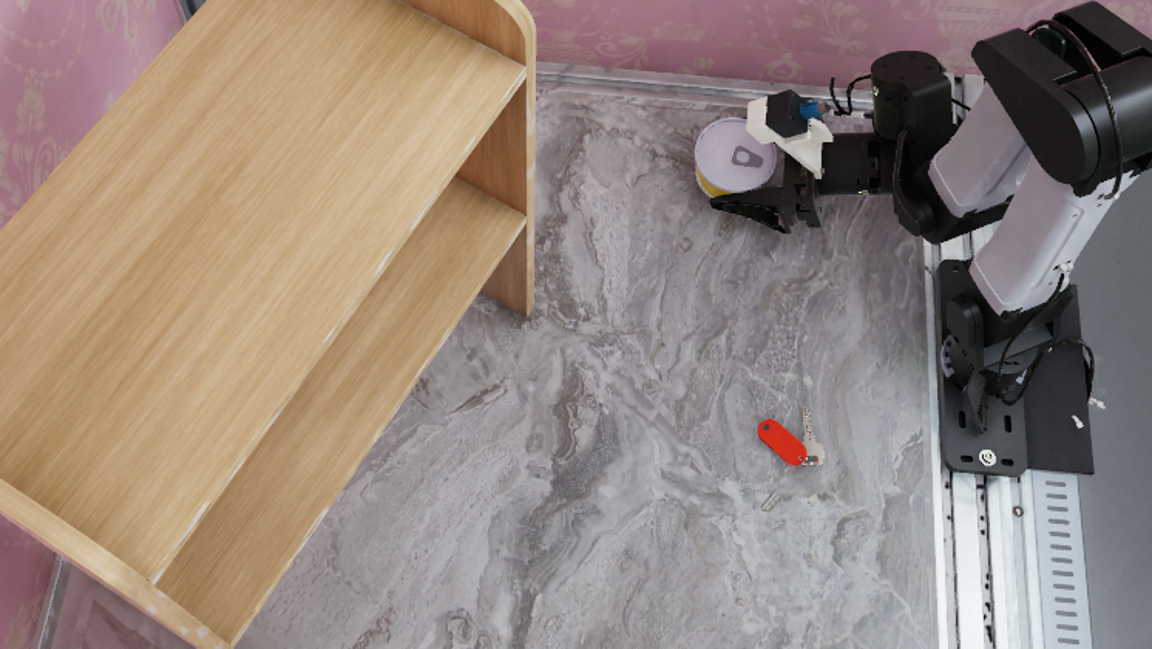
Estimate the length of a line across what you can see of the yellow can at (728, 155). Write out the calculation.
True span ≈ 7.6 cm
Edges: (695, 161), (775, 148)
Span in the image = √((775 − 695)² + (161 − 148)²) = 81 px
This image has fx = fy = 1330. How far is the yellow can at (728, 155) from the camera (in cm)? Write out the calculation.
Distance from the camera = focal length × true span ÷ span in the image = 1330 × 7.6 ÷ 81 = 124.8 cm
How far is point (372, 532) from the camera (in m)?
1.120
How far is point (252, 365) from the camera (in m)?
0.742
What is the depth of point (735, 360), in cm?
119.9
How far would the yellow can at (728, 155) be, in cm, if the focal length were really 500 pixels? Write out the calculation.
Distance from the camera = focal length × true span ÷ span in the image = 500 × 7.6 ÷ 81 = 46.9 cm
